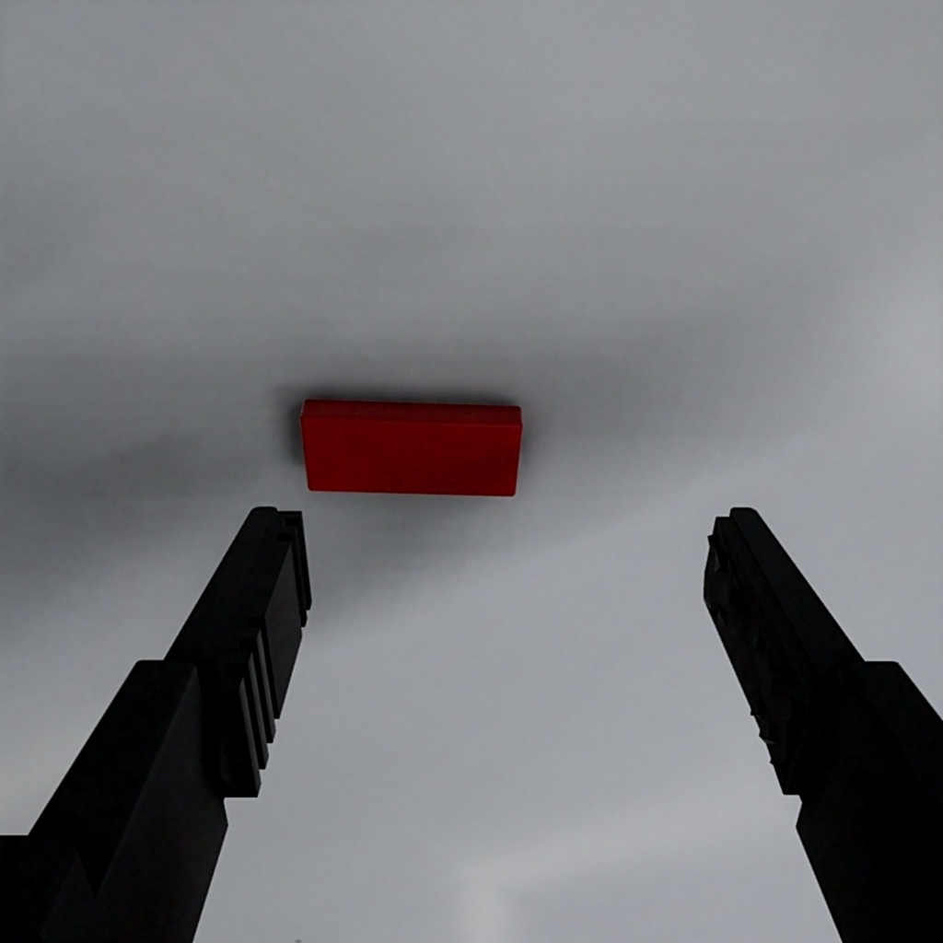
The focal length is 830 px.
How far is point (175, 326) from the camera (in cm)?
15.2
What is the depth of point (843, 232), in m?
0.140
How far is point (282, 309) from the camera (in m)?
0.150
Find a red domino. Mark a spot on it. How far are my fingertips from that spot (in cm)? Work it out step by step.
Where the fingertips would meet: pixel (502, 555), depth ≈ 12.1 cm
Red domino: pixel (417, 459), depth ≈ 16.4 cm
Forward = object depth - fingertip depth = 16.4 - 12.1 = 4.3 cm
Right of the fingertips ≈ -1.5 cm
Down from the fingertips ≈ -1.5 cm
Total distance = √(forward² + right² + down²) = √(4.3² + (-1.5)² + (-1.5)²) = 4.8 cm
